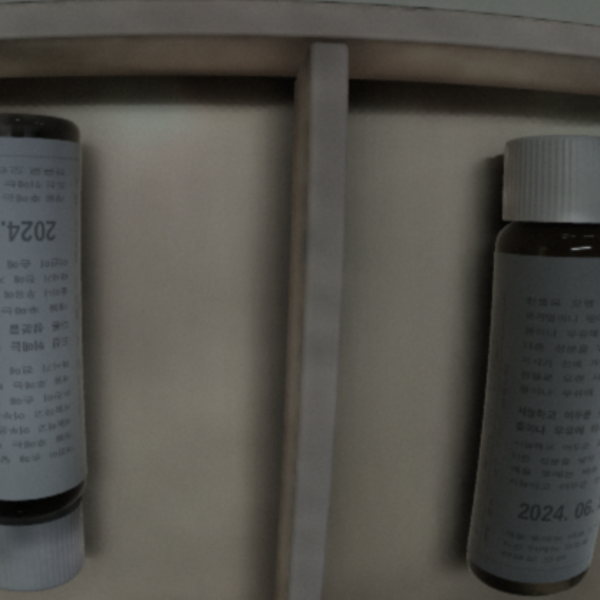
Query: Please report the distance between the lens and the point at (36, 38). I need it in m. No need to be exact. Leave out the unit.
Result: 0.08
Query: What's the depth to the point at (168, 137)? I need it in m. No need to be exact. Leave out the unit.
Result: 0.11
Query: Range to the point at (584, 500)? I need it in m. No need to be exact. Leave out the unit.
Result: 0.10
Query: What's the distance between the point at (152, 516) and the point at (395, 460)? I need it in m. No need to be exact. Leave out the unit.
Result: 0.05
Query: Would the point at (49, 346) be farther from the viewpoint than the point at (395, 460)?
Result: no
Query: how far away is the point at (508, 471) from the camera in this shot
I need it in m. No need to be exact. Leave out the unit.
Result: 0.11
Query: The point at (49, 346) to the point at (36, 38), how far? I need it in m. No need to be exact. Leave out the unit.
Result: 0.05
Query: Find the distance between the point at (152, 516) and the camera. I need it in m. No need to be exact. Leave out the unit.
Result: 0.12
